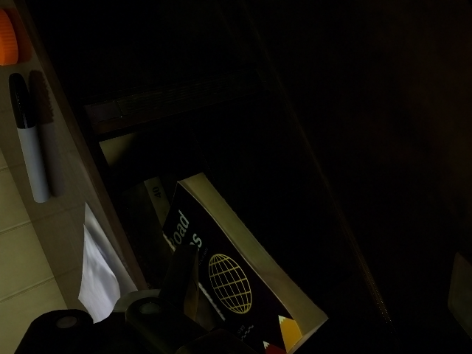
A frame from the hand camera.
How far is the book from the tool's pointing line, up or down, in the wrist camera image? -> 13.3 centimeters down
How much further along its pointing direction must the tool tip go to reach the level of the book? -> ~23.0 centimeters
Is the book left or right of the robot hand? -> left
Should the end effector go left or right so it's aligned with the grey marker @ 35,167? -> left
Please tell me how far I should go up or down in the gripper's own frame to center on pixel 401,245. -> 12.8 centimeters down
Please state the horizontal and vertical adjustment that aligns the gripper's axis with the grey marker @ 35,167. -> 24.5 centimeters to the left, 4.8 centimeters down
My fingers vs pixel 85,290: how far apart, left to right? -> 20.3 centimeters to the left
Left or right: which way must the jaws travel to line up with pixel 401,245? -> right
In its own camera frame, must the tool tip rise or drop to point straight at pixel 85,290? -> down
